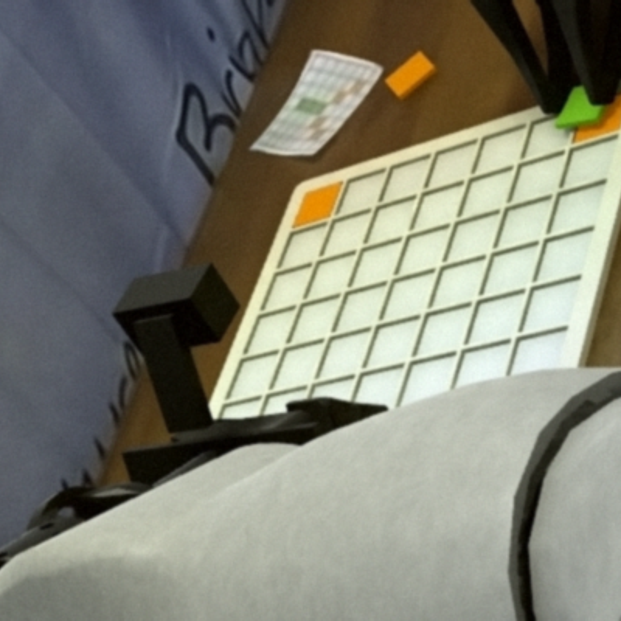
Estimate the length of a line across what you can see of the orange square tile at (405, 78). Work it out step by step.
Real span ≈ 2.6 cm
Opposite edges: (392, 90), (428, 60)
Apparent span = sqrt((428 - 392)^2 + (90 - 60)^2) = 47 px
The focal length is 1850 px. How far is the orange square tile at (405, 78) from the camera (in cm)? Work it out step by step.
Distance = focal length * real span / apparent span = 1850 * 2.6 / 47 = 102.3 cm
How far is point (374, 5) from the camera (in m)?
1.134
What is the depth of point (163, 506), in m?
0.548
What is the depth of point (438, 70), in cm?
103.3
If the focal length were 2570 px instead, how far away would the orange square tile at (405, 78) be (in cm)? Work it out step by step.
Distance = focal length * real span / apparent span = 2570 * 2.6 / 47 = 142.2 cm
